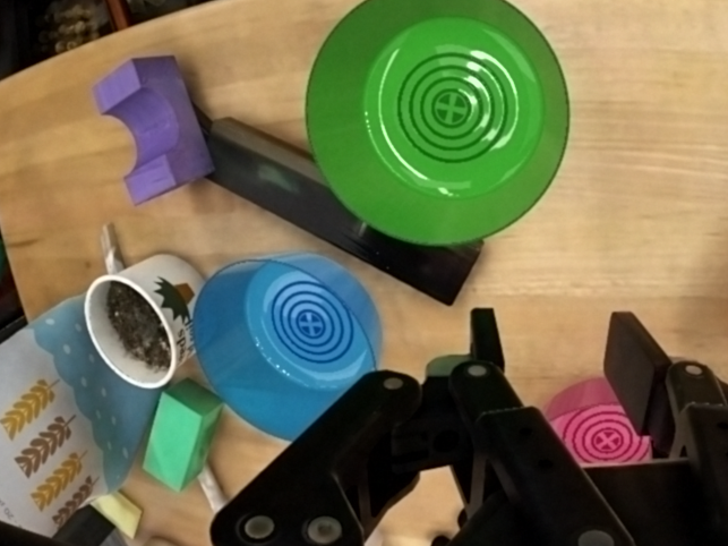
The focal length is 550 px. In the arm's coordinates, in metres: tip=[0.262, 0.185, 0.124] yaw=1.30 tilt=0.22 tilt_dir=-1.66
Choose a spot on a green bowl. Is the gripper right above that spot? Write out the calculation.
Green bowl: pixel (451, 64)
Spot straight below the gripper: (558, 222)
Error right in the image ≈ -0.059 m
Error up in the image ≈ 0.080 m
Image right, in the arm's axes = (cos(yaw), sin(yaw)) = (cos(1.30), sin(1.30)) = (0.267, 0.964)
Image up, in the arm's axes = (-sin(yaw), cos(yaw)) = (-0.964, 0.267)
Move = error right * image right + error up * image up = -0.059 * (0.267, 0.964) + 0.080 * (-0.964, 0.267) = (-0.093, -0.036) m
Goal = tip + move = (0.262, 0.185) + (-0.093, -0.036) = (0.169, 0.149) m
Distance to move = sqrt((-0.093)^2 + (-0.036)^2) = 0.100 m
Lined up (within 0.02 m)? 0.100 >= 0.02, so no
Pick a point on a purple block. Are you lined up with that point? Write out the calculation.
Purple block: pixel (156, 137)
Spot straight below the gripper: (558, 222)
Error right in the image ≈ -0.223 m
Error up in the image ≈ 0.047 m
Image right, in the arm's axes = (cos(yaw), sin(yaw)) = (cos(1.30), sin(1.30)) = (0.267, 0.964)
Image up, in the arm's axes = (-sin(yaw), cos(yaw)) = (-0.964, 0.267)
Move = error right * image right + error up * image up = -0.223 * (0.267, 0.964) + 0.047 * (-0.964, 0.267) = (-0.105, -0.202) m
Goal = tip + move = (0.262, 0.185) + (-0.105, -0.202) = (0.157, -0.017) m
Distance to move = sqrt((-0.105)^2 + (-0.202)^2) = 0.228 m
Lined up (within 0.02 m)? 0.228 >= 0.02, so no
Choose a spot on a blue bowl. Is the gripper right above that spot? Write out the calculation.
Blue bowl: pixel (319, 314)
Spot straight below the gripper: (558, 222)
Error right in the image ≈ -0.138 m
Error up in the image ≈ -0.070 m
Image right, in the arm's axes = (cos(yaw), sin(yaw)) = (cos(1.30), sin(1.30)) = (0.267, 0.964)
Image up, in the arm's axes = (-sin(yaw), cos(yaw)) = (-0.964, 0.267)
Move = error right * image right + error up * image up = -0.138 * (0.267, 0.964) + (-0.070) * (-0.964, 0.267) = (0.031, -0.152) m
Goal = tip + move = (0.262, 0.185) + (0.031, -0.152) = (0.293, 0.033) m
Distance to move = sqrt(0.031^2 + (-0.152)^2) = 0.155 m
Lined up (within 0.02 m)? 0.155 >= 0.02, so no
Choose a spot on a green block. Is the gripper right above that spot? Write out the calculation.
Green block: pixel (180, 451)
Spot straight below the gripper: (558, 222)
Error right in the image ≈ -0.246 m
Error up in the image ≈ -0.176 m
Image right, in the arm's axes = (cos(yaw), sin(yaw)) = (cos(1.30), sin(1.30)) = (0.267, 0.964)
Image up, in the arm's axes = (-sin(yaw), cos(yaw)) = (-0.964, 0.267)
Move = error right * image right + error up * image up = -0.246 * (0.267, 0.964) + (-0.176) * (-0.964, 0.267) = (0.104, -0.284) m
Goal = tip + move = (0.262, 0.185) + (0.104, -0.284) = (0.366, -0.099) m
Distance to move = sqrt(0.104^2 + (-0.284)^2) = 0.302 m
Lined up (within 0.02 m)? 0.302 >= 0.02, so no
